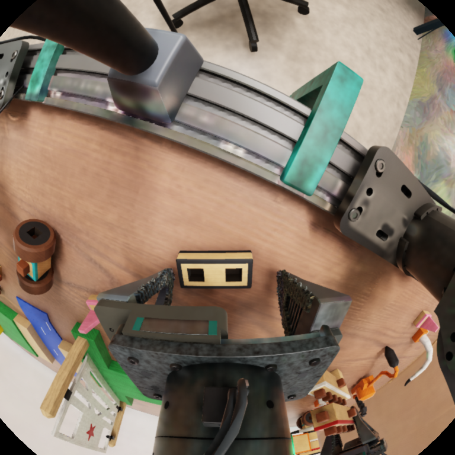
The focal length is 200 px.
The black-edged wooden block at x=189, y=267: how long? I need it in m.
It's 0.063m long.

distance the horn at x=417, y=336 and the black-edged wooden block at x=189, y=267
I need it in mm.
Somewhere around 487mm.

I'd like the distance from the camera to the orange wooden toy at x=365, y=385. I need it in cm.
29.8cm from the camera.

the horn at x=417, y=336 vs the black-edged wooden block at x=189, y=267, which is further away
I'd go with the horn.

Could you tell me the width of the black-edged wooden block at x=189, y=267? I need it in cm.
Around 3.4cm, I'd say.

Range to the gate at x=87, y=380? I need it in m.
It's roughly 0.206m from the lens.

